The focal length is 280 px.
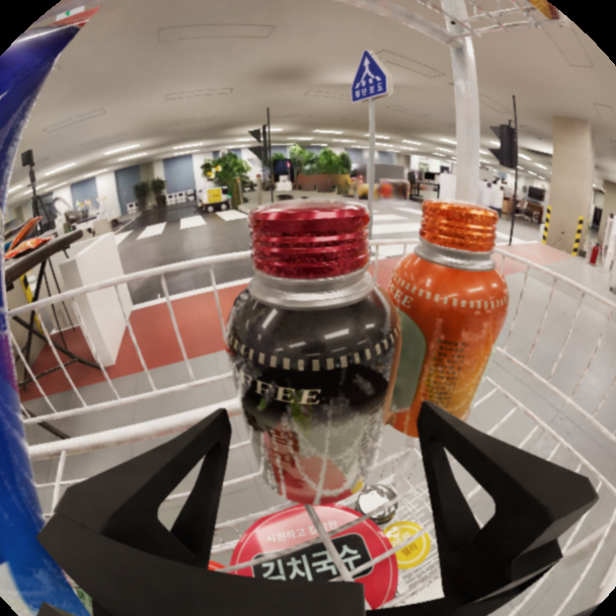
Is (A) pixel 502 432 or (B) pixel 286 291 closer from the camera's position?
(B) pixel 286 291

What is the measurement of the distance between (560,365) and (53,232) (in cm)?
253.7

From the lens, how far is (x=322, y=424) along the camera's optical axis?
3.19 inches

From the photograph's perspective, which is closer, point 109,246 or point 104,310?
point 104,310

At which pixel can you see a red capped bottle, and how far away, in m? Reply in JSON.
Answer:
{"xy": [315, 420], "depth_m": 0.080}

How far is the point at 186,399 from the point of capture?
1.03 metres

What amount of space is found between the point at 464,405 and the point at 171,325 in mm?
1728

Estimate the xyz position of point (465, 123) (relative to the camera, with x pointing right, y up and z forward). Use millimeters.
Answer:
(122, 145, 161)

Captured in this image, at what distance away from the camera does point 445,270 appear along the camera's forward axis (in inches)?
4.33

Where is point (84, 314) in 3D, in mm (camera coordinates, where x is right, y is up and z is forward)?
(-1090, -13, 1065)

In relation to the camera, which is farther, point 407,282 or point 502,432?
point 502,432

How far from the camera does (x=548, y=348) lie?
4.009 feet

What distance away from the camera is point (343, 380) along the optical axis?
0.07 metres

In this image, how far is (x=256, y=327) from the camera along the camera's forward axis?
0.08 m

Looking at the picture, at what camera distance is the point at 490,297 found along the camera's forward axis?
103 millimetres

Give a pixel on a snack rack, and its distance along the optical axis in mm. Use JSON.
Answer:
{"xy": [466, 193], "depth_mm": 185}

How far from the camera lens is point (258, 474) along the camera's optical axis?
136 millimetres

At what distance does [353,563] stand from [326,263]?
19.0cm
